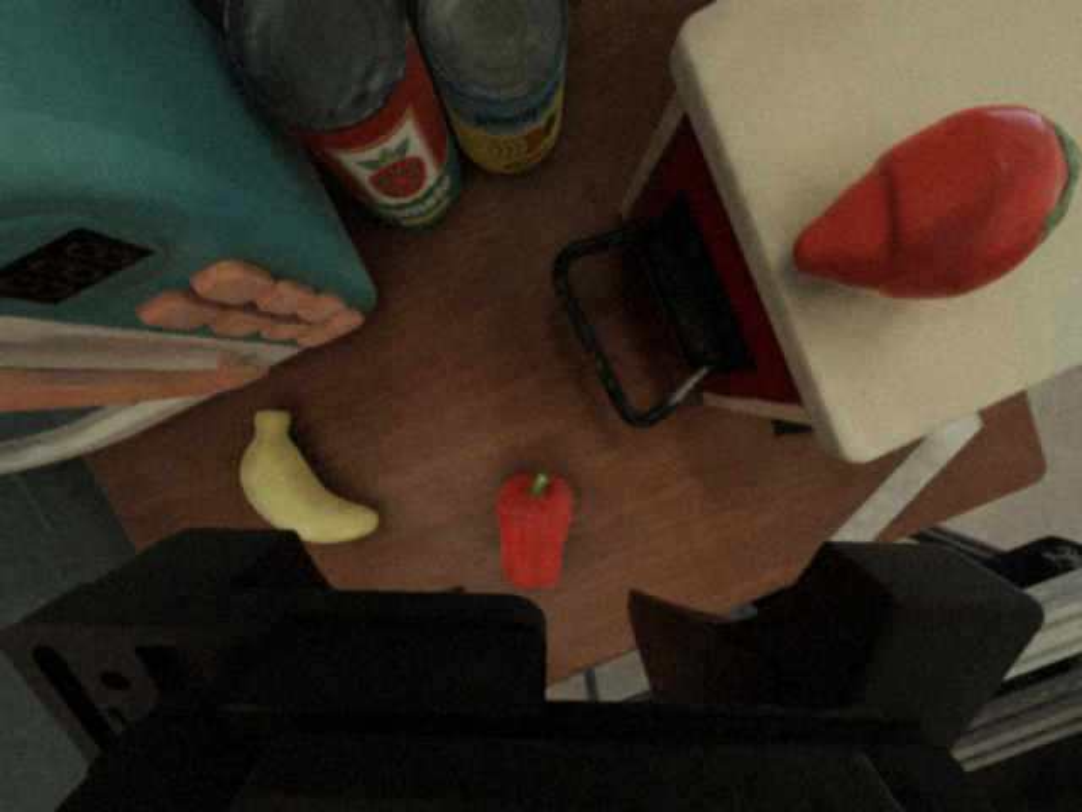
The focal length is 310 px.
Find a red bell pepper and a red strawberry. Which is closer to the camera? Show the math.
Red bell pepper: pixel (519, 518), depth ≈ 16.7 cm
Red strawberry: pixel (908, 219), depth ≈ 6.9 cm
Compare the depths: 6.9 < 16.7
Closer: red strawberry
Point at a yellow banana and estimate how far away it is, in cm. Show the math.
Pixel: (283, 482)
Opposite edges: (253, 440), (342, 541)
Span in the image = √((342 − 253)² + (541 − 440)²) = 135 px
Real span ≈ 7.8 cm
Distance from the camera = focal length × real span / span in the image = 310 × 7.8 / 135 = 17.9 cm
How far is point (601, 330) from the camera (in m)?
0.200
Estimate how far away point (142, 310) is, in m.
0.100
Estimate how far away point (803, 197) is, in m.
0.096
